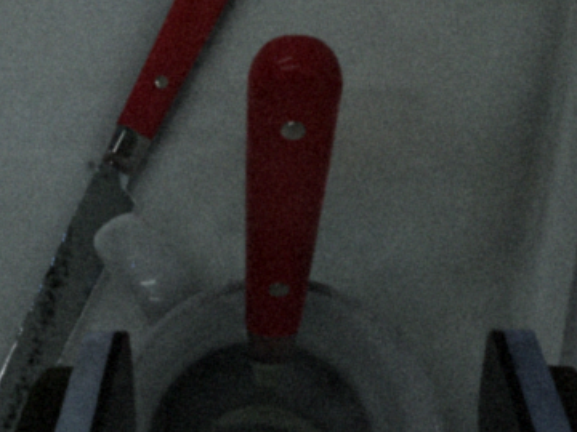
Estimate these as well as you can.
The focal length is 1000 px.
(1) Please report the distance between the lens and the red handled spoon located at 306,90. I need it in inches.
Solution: 7.2 in, roughly.
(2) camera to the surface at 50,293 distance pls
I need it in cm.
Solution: The camera is 32.8 cm from the surface at 50,293.
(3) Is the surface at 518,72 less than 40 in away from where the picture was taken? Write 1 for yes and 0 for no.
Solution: 1
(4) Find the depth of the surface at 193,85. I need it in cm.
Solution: It's 35.6 cm away.
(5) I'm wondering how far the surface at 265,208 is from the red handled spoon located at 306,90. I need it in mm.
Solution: The distance is about 34 mm.
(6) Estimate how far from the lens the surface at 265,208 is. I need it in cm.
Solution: It's 20.7 cm away.
